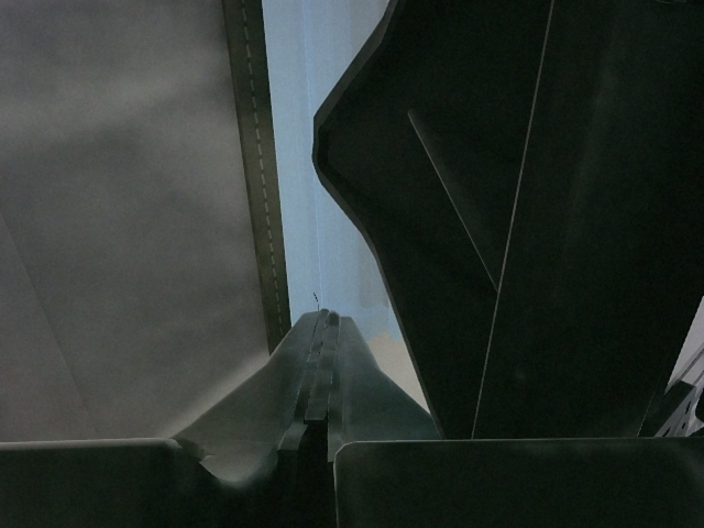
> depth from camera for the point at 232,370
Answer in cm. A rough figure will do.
15cm
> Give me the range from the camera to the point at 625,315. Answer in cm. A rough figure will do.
6cm
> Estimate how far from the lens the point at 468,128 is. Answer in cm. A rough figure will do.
9cm
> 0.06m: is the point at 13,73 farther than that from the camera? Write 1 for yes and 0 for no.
1
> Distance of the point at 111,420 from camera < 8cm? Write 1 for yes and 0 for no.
0
